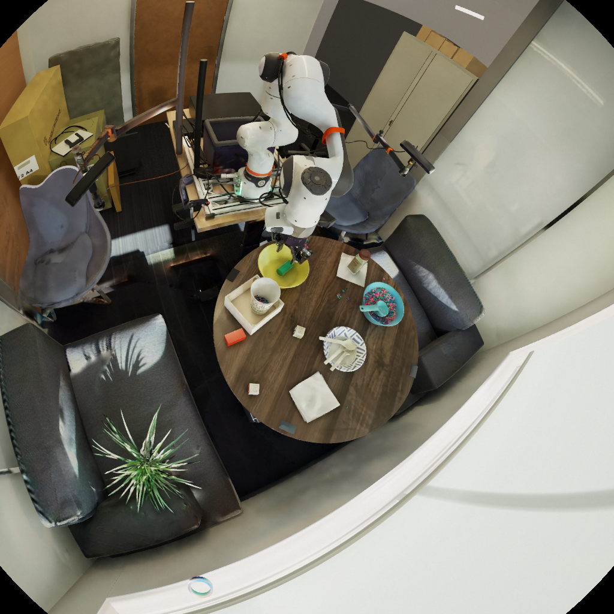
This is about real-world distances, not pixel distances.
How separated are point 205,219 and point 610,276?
2353 millimetres

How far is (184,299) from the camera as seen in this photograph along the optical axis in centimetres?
187.4

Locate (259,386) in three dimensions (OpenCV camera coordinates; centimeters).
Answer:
(-14.0, 23.6, 79.2)

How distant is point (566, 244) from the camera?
1204 mm

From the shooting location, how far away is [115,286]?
172.8 centimetres

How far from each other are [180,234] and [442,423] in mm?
2271

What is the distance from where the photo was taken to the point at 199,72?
2.363 ft

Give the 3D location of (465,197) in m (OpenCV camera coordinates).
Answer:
(1.221, -0.843, 1.776)

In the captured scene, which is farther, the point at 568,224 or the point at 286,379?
the point at 568,224

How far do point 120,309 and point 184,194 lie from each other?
3.644 ft

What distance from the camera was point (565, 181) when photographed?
3.464 ft

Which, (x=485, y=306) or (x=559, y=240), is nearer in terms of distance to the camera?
(x=559, y=240)

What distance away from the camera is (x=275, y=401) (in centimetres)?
78.8

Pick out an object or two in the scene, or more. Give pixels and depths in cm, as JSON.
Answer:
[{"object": "paper cup", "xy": [272, 295], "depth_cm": 86.1}, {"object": "tall carton", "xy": [35, 158], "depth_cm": 102.8}, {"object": "white napkin", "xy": [357, 278], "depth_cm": 106.5}, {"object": "potted plant", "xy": [147, 456], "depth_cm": 97.6}, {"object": "chair", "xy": [54, 229], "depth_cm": 126.5}]

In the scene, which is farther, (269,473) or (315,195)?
(269,473)

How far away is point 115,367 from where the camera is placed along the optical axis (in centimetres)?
118.6

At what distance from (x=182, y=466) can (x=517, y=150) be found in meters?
2.74

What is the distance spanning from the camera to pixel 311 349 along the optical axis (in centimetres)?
89.0
